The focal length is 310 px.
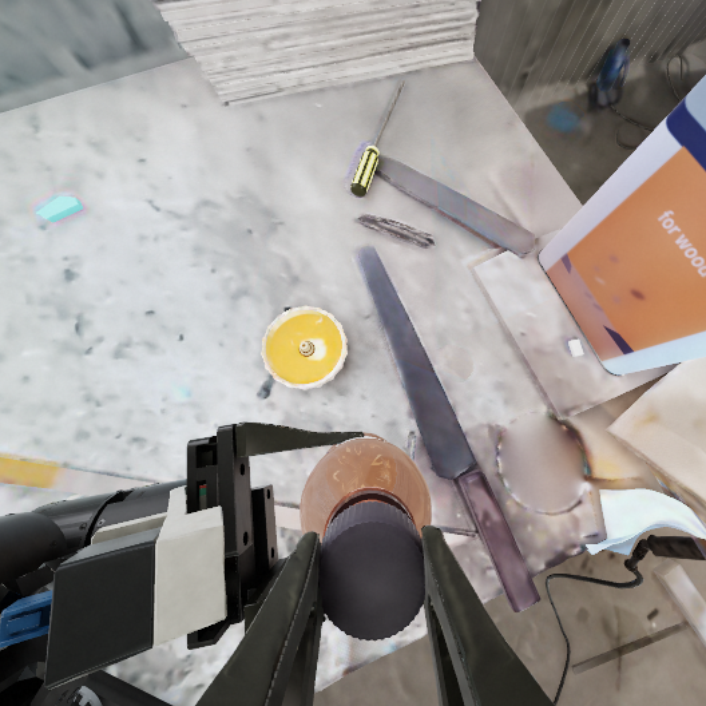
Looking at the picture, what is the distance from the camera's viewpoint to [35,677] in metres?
0.188

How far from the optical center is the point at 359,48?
45.9cm

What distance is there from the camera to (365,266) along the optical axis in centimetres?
41.9

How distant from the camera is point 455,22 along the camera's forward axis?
0.442 m

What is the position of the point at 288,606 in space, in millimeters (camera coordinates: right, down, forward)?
(-12, 50, 66)

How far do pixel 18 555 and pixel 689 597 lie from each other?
1.887 m

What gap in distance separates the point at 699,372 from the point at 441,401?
288 mm

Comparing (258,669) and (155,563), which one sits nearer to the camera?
(258,669)

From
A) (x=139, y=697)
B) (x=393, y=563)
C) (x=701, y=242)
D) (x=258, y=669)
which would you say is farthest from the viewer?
(x=139, y=697)

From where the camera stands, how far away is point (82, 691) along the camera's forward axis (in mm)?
318

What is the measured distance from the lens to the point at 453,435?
35.3 cm

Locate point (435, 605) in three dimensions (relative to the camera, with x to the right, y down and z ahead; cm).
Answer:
(1.9, 5.5, 7.0)

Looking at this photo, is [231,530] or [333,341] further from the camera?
[333,341]

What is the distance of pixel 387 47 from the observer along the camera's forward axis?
46.2 centimetres

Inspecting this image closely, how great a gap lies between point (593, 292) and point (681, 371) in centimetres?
13.8

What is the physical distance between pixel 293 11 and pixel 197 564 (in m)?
0.616

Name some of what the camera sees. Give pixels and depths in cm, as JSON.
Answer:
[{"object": "hand saw", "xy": [435, 417], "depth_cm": 36.0}, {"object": "dark bottle cap", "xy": [357, 546], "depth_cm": 8.5}, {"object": "board", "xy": [552, 372], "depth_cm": 35.7}, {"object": "white wooden slat", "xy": [679, 595], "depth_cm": 111.2}]

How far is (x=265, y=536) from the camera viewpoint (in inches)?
8.56
